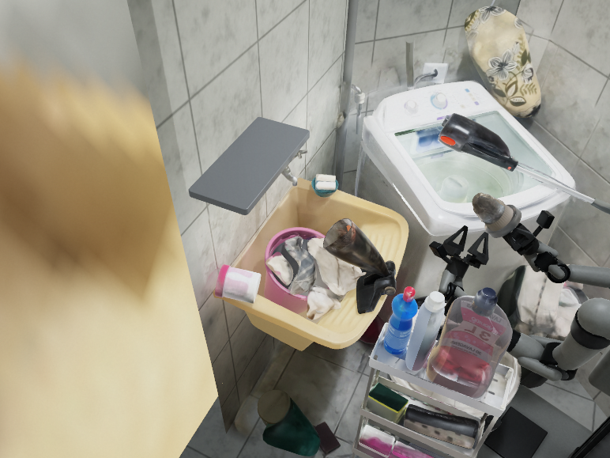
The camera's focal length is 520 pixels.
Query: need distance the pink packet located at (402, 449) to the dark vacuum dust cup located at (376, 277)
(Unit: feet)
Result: 2.0
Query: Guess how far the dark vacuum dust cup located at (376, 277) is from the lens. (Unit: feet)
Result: 5.2
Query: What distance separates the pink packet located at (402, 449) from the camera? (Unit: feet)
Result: 5.7
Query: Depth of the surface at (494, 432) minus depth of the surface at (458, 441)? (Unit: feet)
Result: 1.5
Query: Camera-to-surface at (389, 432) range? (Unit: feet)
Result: 5.9
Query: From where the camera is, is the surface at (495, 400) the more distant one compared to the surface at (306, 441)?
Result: no
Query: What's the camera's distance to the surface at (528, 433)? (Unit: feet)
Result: 6.3
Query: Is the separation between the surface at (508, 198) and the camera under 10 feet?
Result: yes
